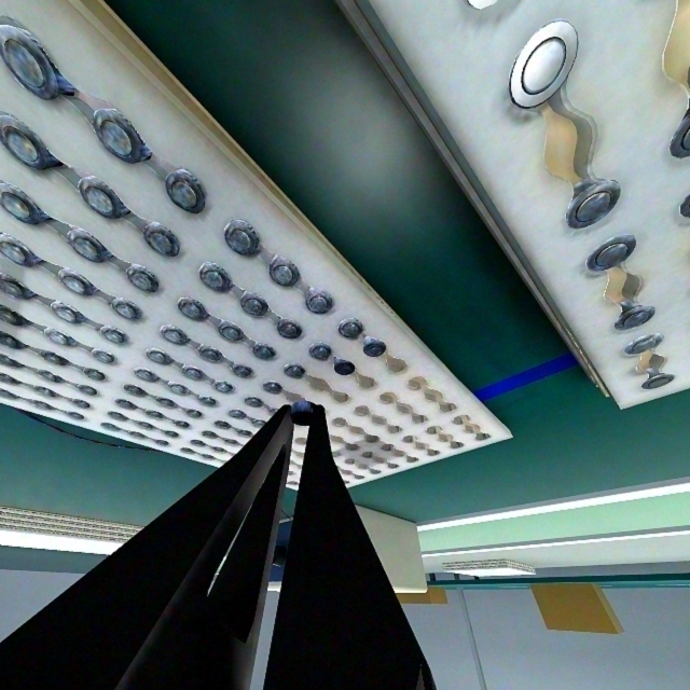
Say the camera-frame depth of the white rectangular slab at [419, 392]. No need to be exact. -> About 15 cm from the camera.
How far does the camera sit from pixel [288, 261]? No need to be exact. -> I'd estimate 9 cm.
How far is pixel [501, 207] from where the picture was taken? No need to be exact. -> 7 cm, roughly.
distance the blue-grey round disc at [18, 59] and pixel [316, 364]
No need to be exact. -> Looks like 13 cm.
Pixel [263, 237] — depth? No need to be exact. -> About 9 cm.
